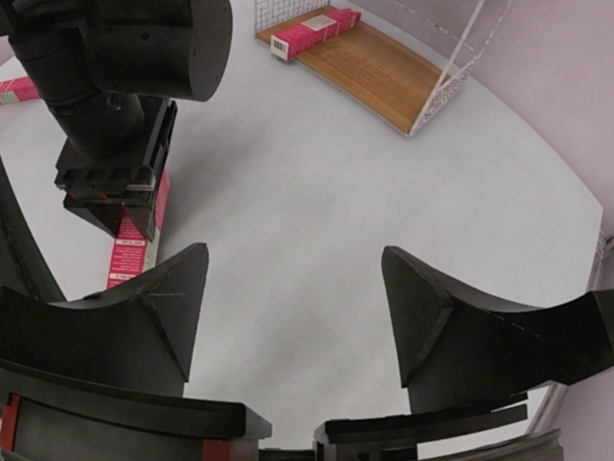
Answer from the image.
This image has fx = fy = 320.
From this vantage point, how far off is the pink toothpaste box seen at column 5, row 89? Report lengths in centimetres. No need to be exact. That's 35cm.
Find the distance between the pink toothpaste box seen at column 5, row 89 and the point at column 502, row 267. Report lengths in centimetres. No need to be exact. Roughly 82cm.
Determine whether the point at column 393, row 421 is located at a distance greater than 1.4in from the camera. yes
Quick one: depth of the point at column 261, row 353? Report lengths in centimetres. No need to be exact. 28cm or so.
